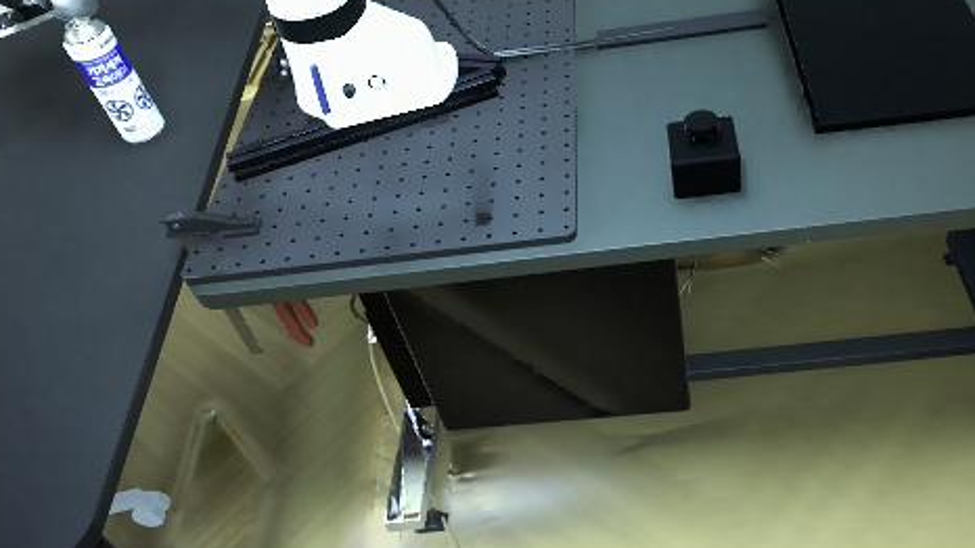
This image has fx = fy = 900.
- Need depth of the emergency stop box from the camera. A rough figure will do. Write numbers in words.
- One hundred two centimetres
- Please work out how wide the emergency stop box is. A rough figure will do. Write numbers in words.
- Eight centimetres
